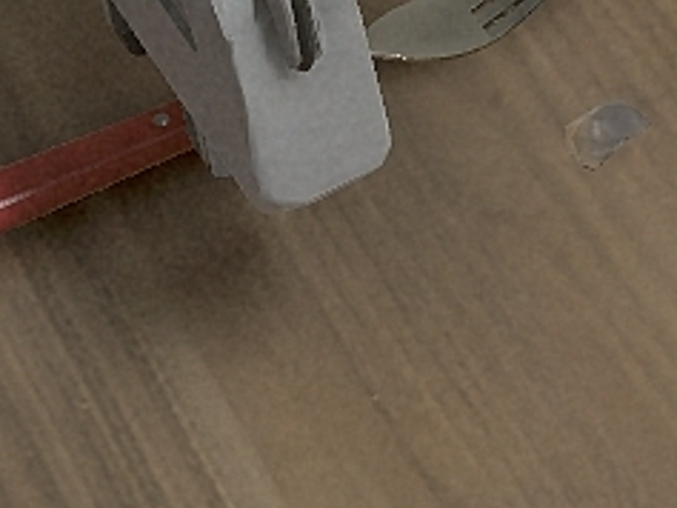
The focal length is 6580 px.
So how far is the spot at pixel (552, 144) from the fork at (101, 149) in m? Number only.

0.12

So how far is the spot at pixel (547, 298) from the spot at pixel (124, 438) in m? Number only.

0.11

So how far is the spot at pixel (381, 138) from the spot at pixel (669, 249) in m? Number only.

0.11

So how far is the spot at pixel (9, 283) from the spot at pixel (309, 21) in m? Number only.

0.17

